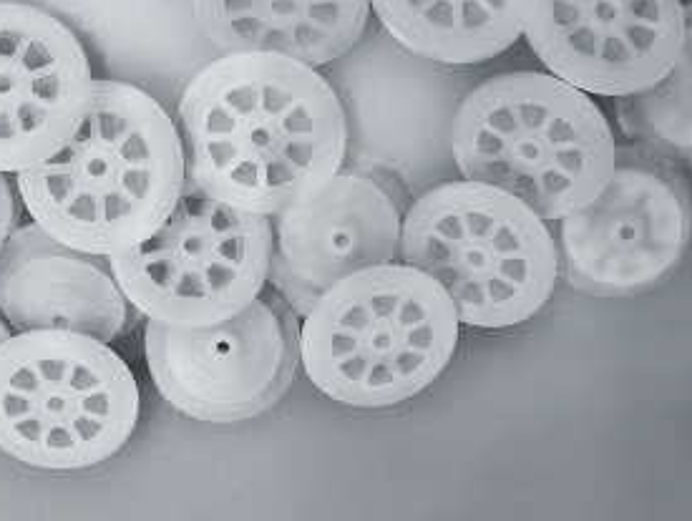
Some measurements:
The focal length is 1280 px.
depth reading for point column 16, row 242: 22 cm
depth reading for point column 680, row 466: 22 cm
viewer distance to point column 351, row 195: 22 cm
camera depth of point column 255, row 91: 21 cm
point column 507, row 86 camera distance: 21 cm
